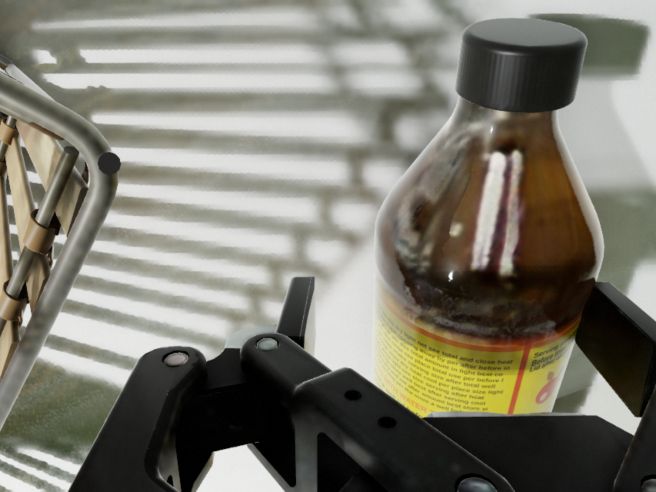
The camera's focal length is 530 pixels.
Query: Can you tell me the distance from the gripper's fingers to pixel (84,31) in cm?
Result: 13.6 cm
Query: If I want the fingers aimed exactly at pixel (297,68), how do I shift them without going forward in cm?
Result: 4.7 cm left, 6.8 cm up
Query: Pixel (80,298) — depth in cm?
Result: 22.1 cm
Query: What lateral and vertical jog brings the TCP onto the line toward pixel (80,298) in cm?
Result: 14.2 cm left, 2.4 cm down
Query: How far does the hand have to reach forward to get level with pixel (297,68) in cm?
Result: 2.3 cm
